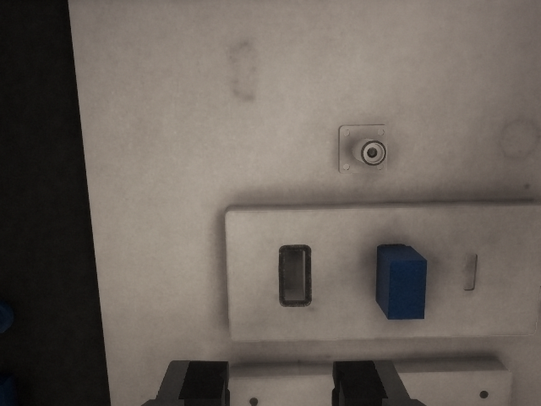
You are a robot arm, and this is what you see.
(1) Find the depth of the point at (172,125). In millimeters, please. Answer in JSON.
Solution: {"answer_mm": 154}
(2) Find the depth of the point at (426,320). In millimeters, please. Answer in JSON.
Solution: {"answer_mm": 161}
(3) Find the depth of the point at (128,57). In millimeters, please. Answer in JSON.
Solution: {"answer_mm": 149}
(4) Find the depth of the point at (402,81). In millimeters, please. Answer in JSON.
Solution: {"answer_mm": 152}
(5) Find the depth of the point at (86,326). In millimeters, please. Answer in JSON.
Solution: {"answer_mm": 176}
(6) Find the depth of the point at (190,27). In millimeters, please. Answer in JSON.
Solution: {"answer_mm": 147}
